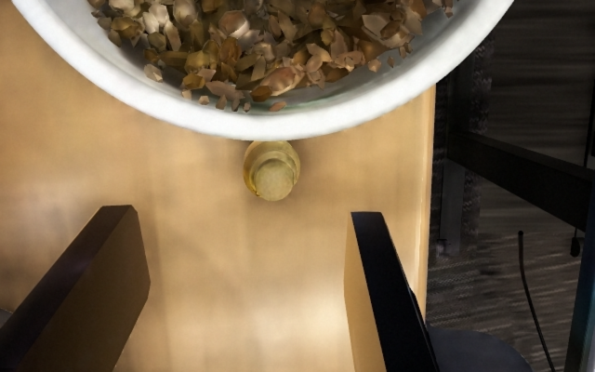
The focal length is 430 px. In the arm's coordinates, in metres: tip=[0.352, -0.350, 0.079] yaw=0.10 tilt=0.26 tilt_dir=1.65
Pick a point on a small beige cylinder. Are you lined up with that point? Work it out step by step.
Small beige cylinder: pixel (271, 169)
Where the gripper would land: (260, 198)
Offset right in the image ≈ 0.005 m
Offset up in the image ≈ 0.014 m
Image right, in the arm's axes = (cos(yaw), sin(yaw)) = (cos(0.10), sin(0.10)) = (0.995, 0.100)
Image up, in the arm's axes = (-sin(yaw), cos(yaw)) = (-0.100, 0.995)
Move = offset right × image right + offset up × image up = 0.005 × (0.995, 0.100) + 0.014 × (-0.100, 0.995) = (0.004, 0.014) m
Target = tip + move = (0.352, -0.350) + (0.004, 0.014) = (0.356, -0.336) m
Length of the move = √(0.004² + 0.014²) = 0.015 m
Lined up (within 0.02 m)? 0.015 < 0.02, so yes
